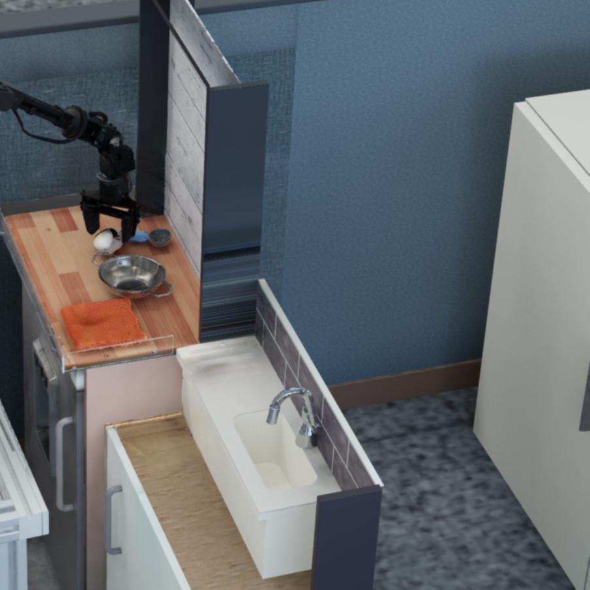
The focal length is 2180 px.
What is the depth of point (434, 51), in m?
3.594
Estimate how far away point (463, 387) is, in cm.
402.9
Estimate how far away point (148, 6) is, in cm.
321.7
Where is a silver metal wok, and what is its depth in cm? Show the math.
Position in the image: (120, 276)
Edges: (98, 273), (164, 279)
Size in the image = sqrt((164 - 98)^2 + (279 - 273)^2) = 66 px
Physical size ≈ 10.0 cm
Distance = focal length * physical size / size in the image = 2180 * 10.0 / 66 = 330.3 cm
